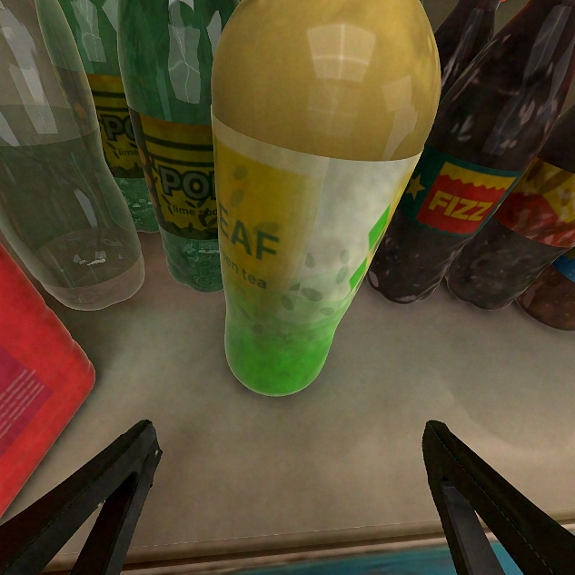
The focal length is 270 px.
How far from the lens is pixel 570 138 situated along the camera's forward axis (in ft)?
0.529

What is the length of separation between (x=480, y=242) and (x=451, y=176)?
3.82 inches

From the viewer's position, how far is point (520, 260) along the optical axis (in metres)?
0.204

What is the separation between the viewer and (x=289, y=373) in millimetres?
139

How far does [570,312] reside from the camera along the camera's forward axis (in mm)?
223

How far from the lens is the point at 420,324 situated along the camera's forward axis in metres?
0.225

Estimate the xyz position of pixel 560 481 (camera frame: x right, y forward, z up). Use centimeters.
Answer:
(15.8, 15.4, -11.2)

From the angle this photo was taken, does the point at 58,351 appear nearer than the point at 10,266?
No

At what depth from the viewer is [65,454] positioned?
13.3 cm

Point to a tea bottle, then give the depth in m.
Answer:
[318,131], 0.058 m

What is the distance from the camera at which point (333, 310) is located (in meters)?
0.107

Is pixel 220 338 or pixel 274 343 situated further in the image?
pixel 220 338

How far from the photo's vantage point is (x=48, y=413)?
0.405 feet

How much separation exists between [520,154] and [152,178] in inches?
7.93

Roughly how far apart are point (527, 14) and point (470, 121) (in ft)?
0.149

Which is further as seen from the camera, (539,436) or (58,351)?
(539,436)

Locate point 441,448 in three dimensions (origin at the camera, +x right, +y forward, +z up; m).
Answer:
(0.044, 0.077, -0.046)

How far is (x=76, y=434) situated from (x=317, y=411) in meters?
0.130
